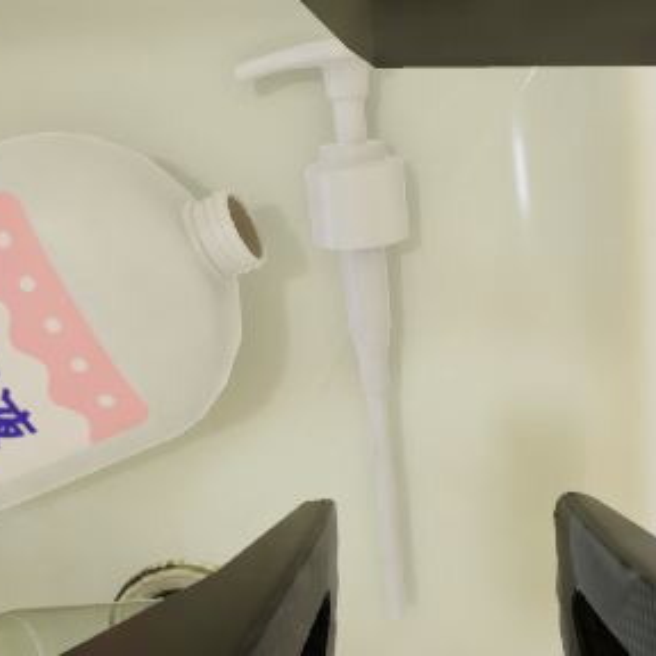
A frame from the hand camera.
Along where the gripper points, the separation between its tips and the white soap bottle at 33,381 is 3.1 inches.
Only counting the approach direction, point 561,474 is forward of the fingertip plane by 4.2 inches.
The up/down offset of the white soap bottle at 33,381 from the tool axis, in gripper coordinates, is 0.5 inches down.
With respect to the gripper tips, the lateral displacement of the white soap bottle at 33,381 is 4.1 inches left.
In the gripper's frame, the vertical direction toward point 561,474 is down.
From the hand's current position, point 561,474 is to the right.
